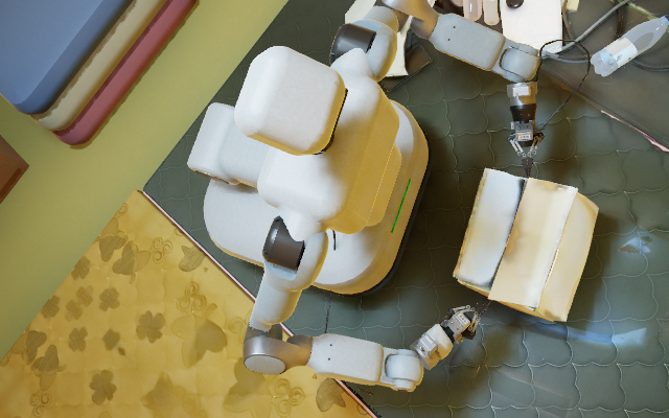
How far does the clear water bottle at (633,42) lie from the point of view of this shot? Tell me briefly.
Around 6.1 feet.
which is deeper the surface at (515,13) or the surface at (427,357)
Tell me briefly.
The surface at (515,13), I'd say.
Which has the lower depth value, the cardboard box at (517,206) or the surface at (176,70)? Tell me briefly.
The cardboard box at (517,206), it seems.
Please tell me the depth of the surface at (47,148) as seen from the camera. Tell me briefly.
Maybe 8.4 feet.
